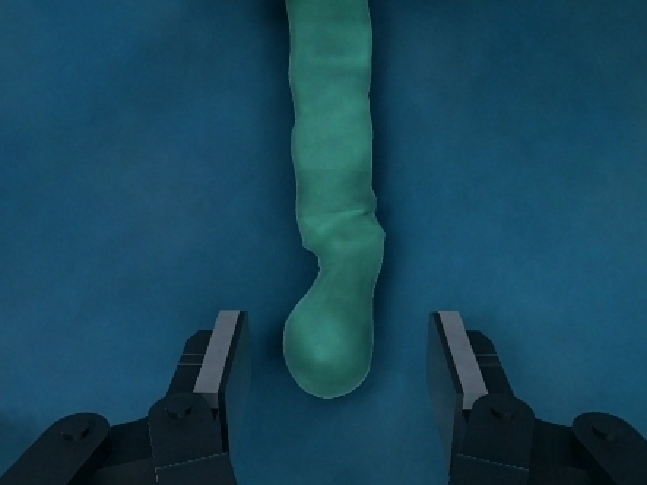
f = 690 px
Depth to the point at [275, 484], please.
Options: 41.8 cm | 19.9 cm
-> 19.9 cm
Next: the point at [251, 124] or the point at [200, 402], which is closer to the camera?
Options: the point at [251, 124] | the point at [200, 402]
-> the point at [200, 402]
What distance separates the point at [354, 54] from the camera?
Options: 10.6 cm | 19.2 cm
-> 19.2 cm
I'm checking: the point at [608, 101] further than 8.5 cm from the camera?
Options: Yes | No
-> Yes
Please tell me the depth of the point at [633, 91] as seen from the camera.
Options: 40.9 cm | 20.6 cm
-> 20.6 cm
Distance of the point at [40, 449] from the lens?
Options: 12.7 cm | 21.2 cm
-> 12.7 cm
